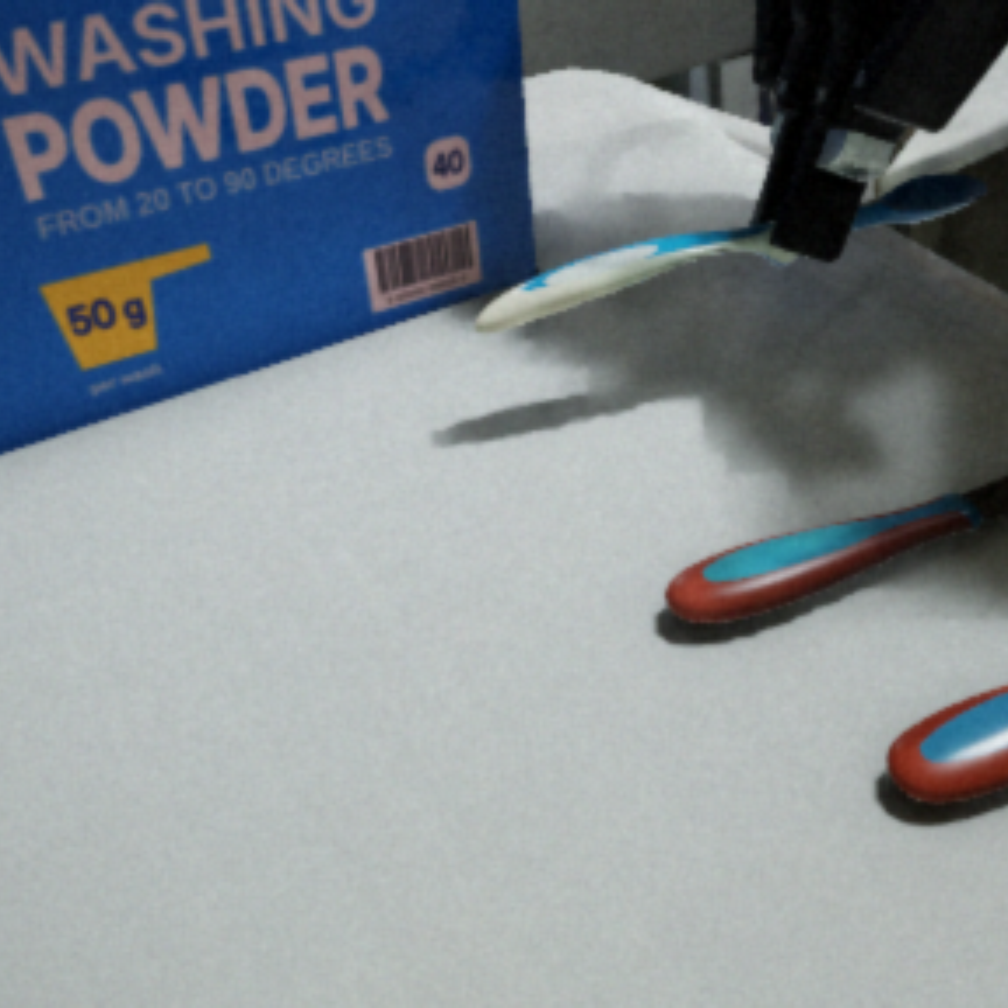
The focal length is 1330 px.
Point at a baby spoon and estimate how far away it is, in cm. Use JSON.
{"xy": [526, 295], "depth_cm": 37.8}
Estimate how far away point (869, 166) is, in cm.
37.6
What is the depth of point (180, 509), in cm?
37.3
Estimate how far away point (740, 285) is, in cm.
46.7
